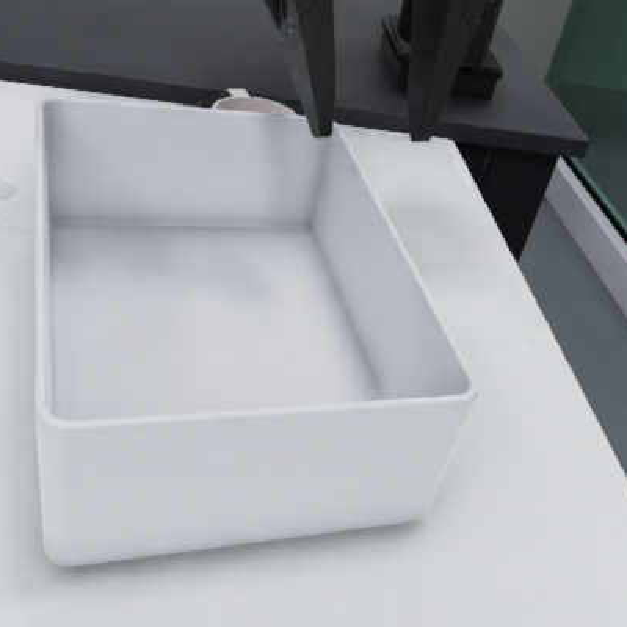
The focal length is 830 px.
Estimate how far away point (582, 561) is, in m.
0.25
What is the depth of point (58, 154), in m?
0.29
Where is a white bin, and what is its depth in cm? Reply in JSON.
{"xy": [282, 329], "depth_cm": 29.5}
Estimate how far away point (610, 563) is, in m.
0.25
